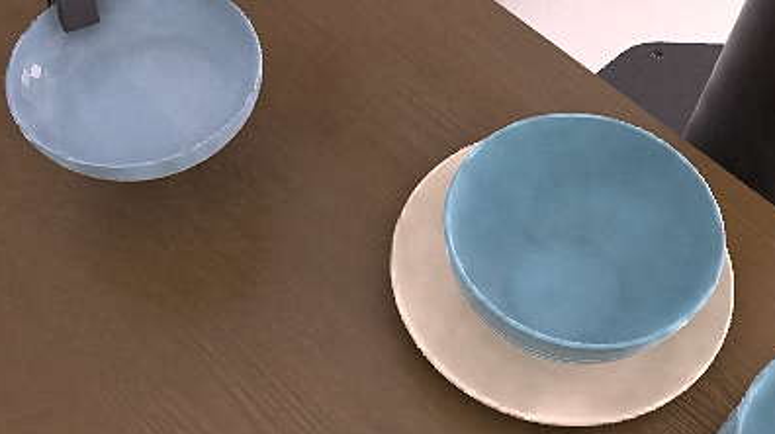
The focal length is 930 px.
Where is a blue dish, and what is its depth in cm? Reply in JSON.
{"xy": [206, 55], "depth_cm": 53.8}
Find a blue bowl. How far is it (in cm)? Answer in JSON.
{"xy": [541, 206], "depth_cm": 53.5}
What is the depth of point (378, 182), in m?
0.566
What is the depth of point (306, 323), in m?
0.522
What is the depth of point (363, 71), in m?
0.605
